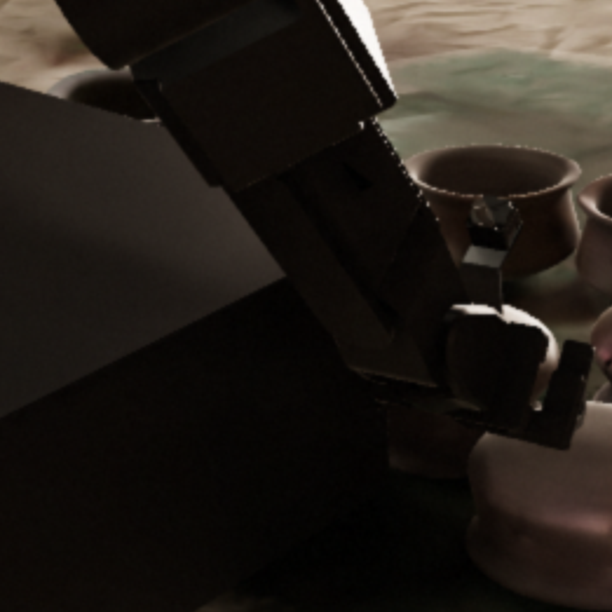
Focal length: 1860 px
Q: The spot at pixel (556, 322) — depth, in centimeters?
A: 175.6cm
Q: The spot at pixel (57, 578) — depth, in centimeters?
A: 114.7cm
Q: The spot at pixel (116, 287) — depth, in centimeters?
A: 123.7cm
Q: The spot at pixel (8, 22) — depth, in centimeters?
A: 274.8cm
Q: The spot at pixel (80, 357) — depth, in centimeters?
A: 114.5cm
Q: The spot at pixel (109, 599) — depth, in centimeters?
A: 118.8cm
